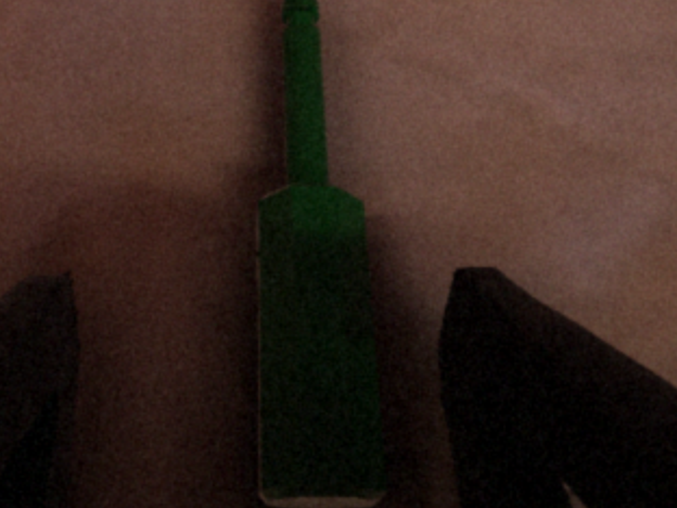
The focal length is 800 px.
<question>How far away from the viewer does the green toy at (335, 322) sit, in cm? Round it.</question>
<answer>10 cm</answer>
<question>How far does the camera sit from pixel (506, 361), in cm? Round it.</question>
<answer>8 cm</answer>
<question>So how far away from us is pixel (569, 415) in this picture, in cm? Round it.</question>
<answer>7 cm</answer>
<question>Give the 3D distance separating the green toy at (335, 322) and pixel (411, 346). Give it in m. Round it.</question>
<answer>0.02 m</answer>
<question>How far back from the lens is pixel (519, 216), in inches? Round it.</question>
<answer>5 in</answer>
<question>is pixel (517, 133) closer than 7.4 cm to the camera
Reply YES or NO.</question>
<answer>NO</answer>
